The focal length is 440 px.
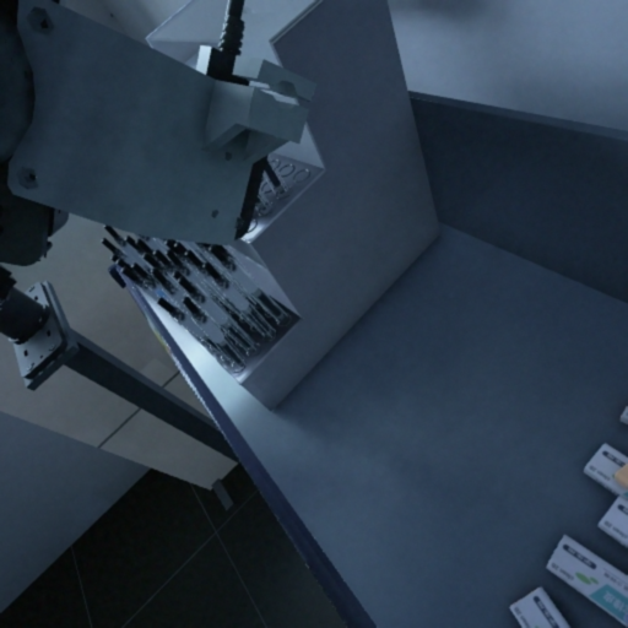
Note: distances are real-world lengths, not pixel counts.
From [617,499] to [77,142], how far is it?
0.321 m

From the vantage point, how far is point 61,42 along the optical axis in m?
0.114

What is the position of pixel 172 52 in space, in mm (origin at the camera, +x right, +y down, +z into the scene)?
(-126, -233, 387)

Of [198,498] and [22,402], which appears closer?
[22,402]

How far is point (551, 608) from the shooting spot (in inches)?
9.51

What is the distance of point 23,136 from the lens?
12.0 centimetres

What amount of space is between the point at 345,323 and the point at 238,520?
5.103 feet

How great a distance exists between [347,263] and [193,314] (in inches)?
5.52

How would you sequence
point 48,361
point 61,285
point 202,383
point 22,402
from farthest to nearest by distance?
point 22,402, point 61,285, point 48,361, point 202,383

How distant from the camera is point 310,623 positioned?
1408mm

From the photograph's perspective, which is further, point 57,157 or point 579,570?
point 579,570

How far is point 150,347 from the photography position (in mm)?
1275

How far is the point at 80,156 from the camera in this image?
0.125 metres

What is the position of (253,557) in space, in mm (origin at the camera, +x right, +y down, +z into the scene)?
(-223, 896, 1601)

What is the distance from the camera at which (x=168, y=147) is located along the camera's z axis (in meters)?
0.133

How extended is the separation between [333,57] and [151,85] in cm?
19.2

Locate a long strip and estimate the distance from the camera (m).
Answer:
(313, 561), 0.317 m

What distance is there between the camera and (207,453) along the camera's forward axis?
1691 mm
